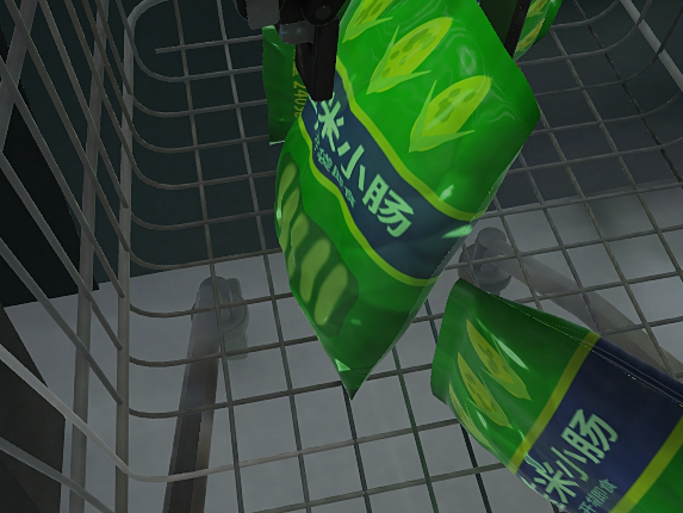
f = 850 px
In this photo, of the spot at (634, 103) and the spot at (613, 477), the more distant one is the spot at (634, 103).
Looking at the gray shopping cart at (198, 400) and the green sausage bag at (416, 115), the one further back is the gray shopping cart.
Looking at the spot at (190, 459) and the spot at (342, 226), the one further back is the spot at (190, 459).
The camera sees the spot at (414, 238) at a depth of thirty-two centimetres.
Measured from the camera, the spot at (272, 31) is forty-one centimetres away.
